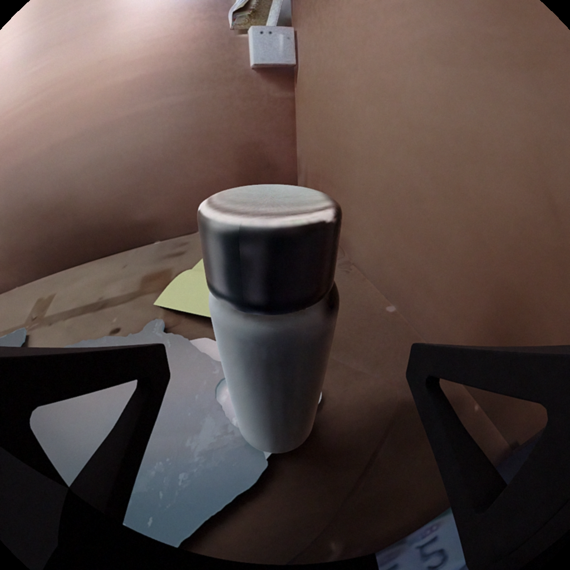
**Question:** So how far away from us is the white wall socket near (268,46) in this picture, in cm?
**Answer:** around 35.1 cm

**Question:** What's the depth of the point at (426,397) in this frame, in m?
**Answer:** around 0.071 m

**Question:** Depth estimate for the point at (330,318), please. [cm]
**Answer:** around 11.3 cm

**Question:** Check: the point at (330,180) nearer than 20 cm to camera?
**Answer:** no

